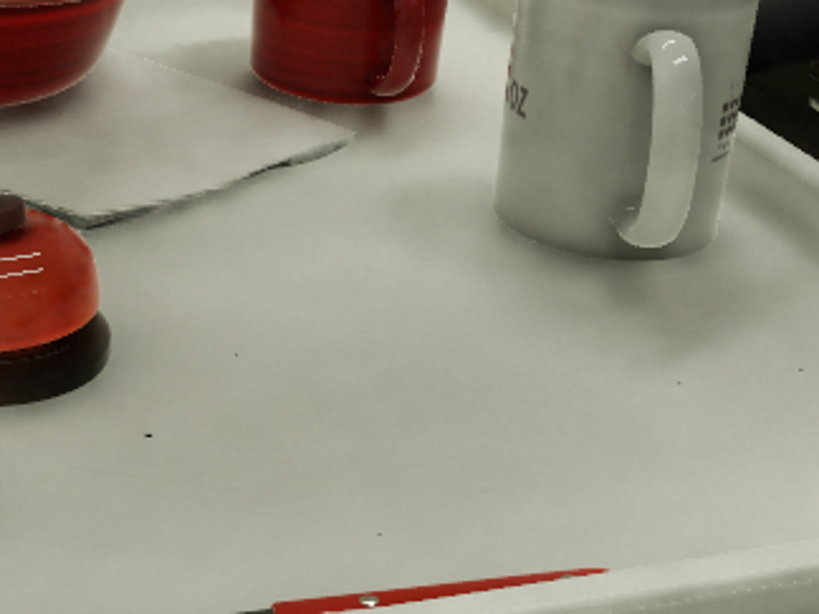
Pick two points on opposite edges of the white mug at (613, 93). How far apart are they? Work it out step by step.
Actual span ~ 7.9 cm
Edges: (506, 80), (737, 109)
Apparent span = sqrt((737 - 506)**2 + (109 - 80)**2) = 233 px
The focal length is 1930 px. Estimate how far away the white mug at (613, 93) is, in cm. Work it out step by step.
Depth = focal length * actual span / apparent span = 1930 * 7.9 / 233 = 65.4 cm
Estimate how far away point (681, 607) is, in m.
0.450
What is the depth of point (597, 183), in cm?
64.9
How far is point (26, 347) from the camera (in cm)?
53.3
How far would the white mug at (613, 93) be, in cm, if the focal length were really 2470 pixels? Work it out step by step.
Depth = focal length * actual span / apparent span = 2470 * 7.9 / 233 = 83.7 cm
